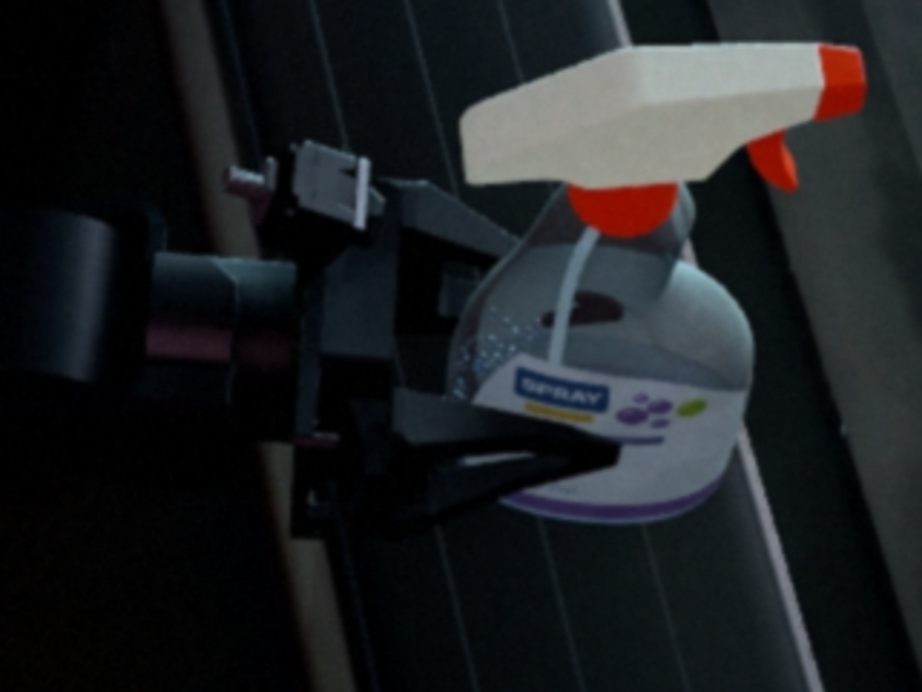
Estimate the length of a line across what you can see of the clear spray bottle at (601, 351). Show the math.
Physical size ~ 9.5 cm
Edge pixels: (448, 351), (752, 351)
Size in pixels = 752 - 448 = 304 px
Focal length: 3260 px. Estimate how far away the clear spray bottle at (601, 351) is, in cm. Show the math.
Distance = focal length * physical size / size in pixels = 3260 * 9.5 / 304 = 101.9 cm
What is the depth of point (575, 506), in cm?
106.5
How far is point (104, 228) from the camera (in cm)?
101.7
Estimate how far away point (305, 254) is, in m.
0.954
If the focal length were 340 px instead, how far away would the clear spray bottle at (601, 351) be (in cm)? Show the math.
Distance = focal length * physical size / size in pixels = 340 * 9.5 / 304 = 10.6 cm
